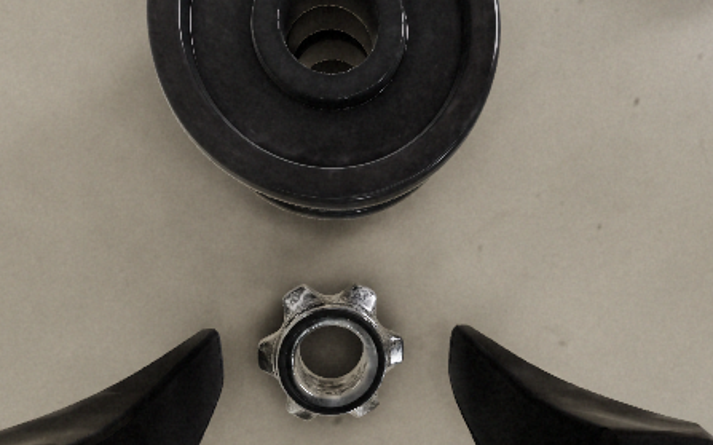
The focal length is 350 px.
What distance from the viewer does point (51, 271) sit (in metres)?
0.130

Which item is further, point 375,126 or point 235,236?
point 235,236

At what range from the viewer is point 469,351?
4.14 inches

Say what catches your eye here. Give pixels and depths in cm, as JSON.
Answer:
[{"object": "silver star nut", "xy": [294, 378], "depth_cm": 11.8}, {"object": "black plate", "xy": [246, 86], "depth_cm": 9.8}]

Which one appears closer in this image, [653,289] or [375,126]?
[375,126]

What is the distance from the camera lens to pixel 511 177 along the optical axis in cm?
14.5

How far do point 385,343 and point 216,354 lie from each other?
0.058 m

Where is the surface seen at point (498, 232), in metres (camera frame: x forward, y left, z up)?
(0.143, -0.058, -0.005)

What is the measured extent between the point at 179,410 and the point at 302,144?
0.078 metres

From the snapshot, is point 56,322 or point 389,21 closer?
point 389,21

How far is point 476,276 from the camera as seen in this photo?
0.465 feet

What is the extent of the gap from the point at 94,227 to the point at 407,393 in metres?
0.136

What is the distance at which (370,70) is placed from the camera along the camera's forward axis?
0.316 ft

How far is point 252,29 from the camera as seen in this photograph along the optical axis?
0.313ft

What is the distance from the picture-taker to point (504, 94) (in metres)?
0.146

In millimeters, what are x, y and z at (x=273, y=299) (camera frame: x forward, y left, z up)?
(135, 32, -31)

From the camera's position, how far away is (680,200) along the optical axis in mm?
150

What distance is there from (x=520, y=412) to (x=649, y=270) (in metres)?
0.113
